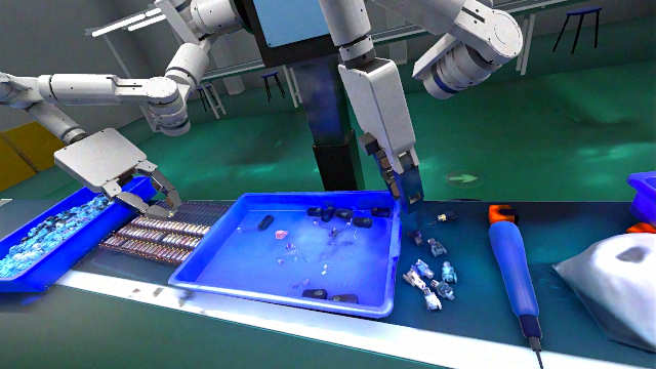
- How much distance separates the camera from the white rail seen at (481, 357)?
A. 1.127 m B. 0.185 m C. 0.338 m D. 0.617 m
- C
- I wonder if point (485, 152) is further away from the camera than the blue tray seen at (210, 264).
A. Yes B. No
- A
- What's the camera's distance to point (364, 173)?
A. 1.307 m B. 2.175 m
- B
